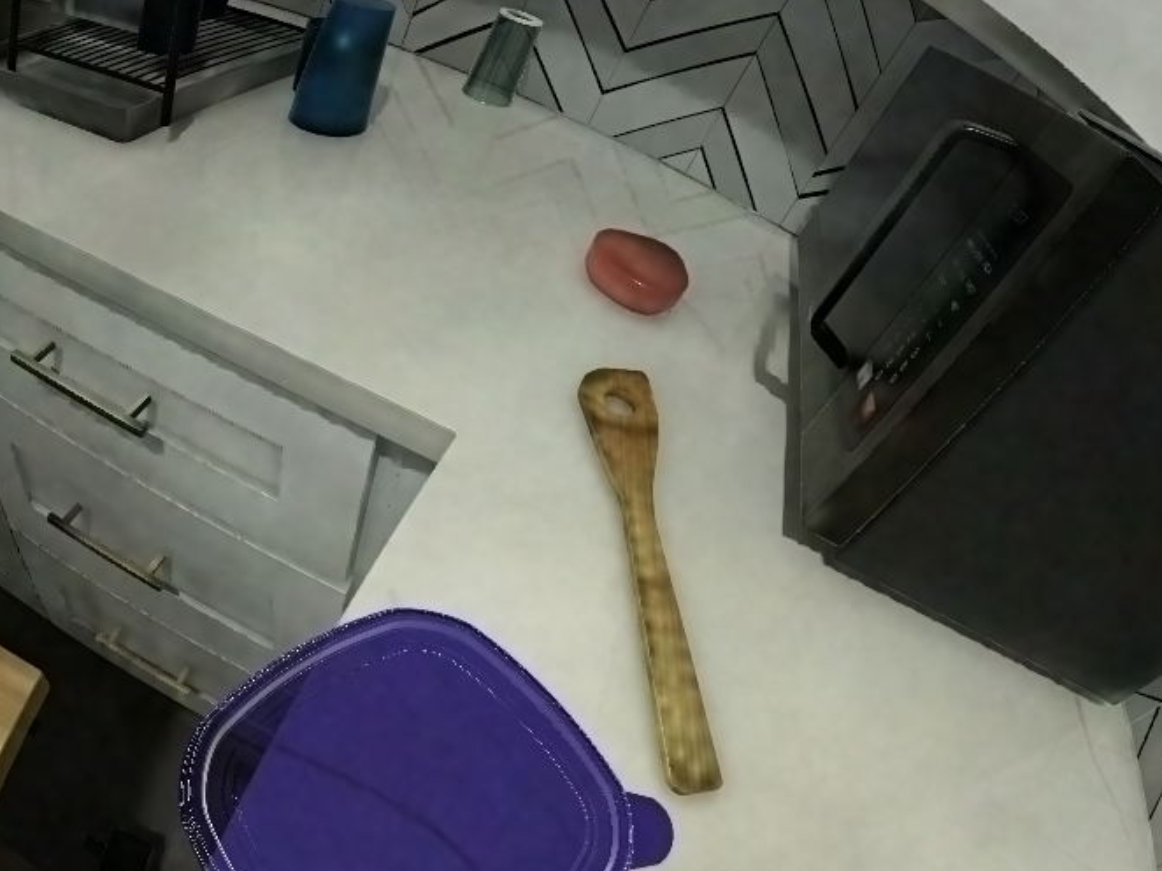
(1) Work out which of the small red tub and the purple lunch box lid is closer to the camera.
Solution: In the comparison between the small red tub and the purple lunch box lid, the closer to the camera is the purple lunch box lid.
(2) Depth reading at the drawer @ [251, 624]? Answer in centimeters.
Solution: The estimated depth of the drawer @ [251, 624] from the camera is 65.0 cm.
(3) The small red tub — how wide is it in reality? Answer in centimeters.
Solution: The real-world width of the small red tub is close to 9.1 cm.
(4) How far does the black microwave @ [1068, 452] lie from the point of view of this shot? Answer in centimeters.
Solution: From the lens, the black microwave @ [1068, 452] is about 35.7 cm away.
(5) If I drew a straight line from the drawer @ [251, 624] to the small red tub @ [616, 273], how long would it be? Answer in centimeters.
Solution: The distance of the drawer @ [251, 624] from the small red tub @ [616, 273] is about 51.0 cm.
